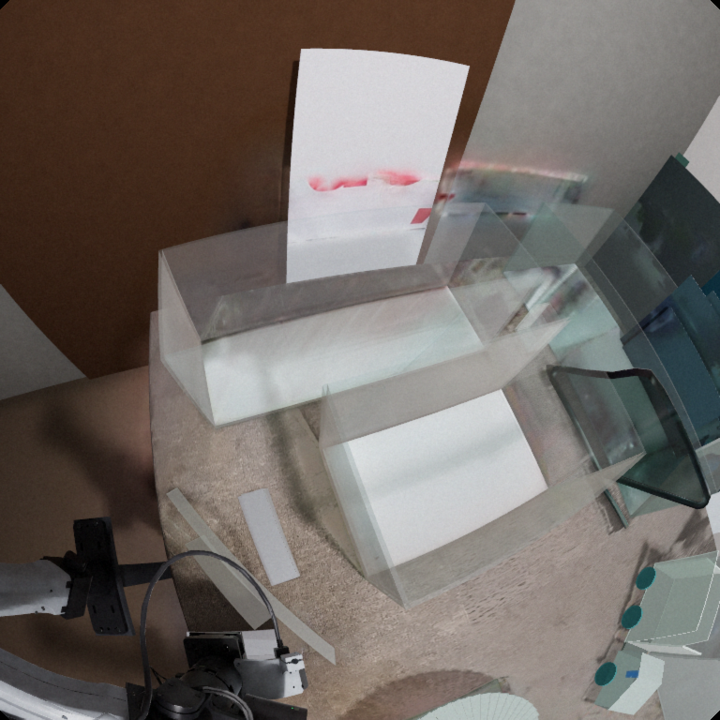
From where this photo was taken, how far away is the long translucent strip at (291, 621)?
40 cm from the camera.
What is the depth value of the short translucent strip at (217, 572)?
It's 43 cm away.
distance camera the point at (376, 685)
Looks like 37 cm.
